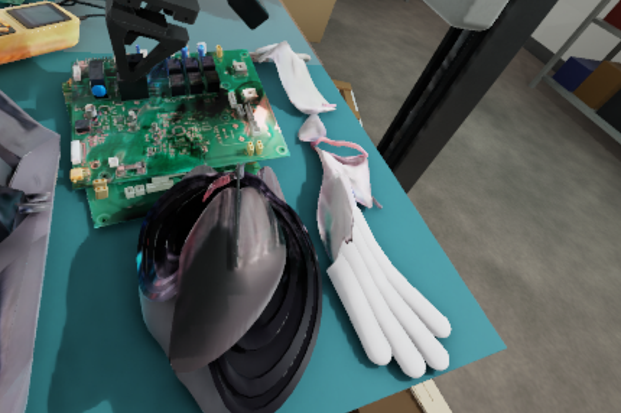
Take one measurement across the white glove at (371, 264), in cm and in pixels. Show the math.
Real size ≈ 24.8 cm
Opposite edges: (312, 141), (424, 373)
Size in pixels = sqrt((424 - 312)^2 + (373 - 141)^2) = 258 px
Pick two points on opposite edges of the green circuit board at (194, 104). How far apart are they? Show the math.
Real size ≈ 20.2 cm
Opposite edges: (72, 124), (265, 94)
Size in pixels = sqrt((265 - 72)^2 + (124 - 94)^2) = 195 px
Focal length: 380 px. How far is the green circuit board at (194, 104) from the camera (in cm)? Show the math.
Distance = focal length * real size / size in pixels = 380 * 20.2 / 195 = 39.4 cm
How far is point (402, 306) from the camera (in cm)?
31.1
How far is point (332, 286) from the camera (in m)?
0.325
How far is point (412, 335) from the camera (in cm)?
29.8
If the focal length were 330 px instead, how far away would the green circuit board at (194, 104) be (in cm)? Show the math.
Distance = focal length * real size / size in pixels = 330 * 20.2 / 195 = 34.2 cm
